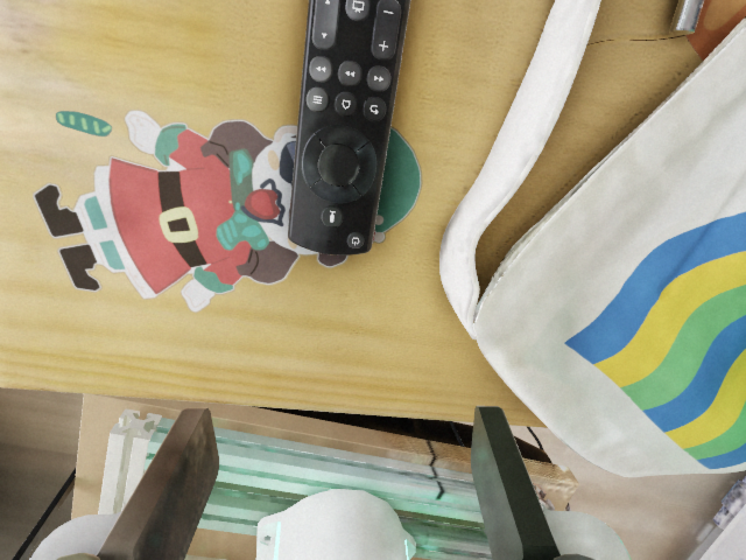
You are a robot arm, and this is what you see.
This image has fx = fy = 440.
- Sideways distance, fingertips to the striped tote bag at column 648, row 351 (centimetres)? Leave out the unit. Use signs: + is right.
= 15.5
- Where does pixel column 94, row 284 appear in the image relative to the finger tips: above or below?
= above
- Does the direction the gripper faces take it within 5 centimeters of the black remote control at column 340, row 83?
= nope
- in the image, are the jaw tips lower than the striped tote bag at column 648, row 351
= yep
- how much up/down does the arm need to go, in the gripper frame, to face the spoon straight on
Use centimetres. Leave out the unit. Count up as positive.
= 10.5
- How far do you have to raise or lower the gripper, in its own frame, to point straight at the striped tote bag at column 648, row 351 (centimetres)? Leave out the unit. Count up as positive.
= -5.2
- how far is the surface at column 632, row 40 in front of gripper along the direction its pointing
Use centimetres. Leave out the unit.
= 11.9
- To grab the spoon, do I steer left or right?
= right
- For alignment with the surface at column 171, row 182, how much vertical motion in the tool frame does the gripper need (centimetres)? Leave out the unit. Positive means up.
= 4.1
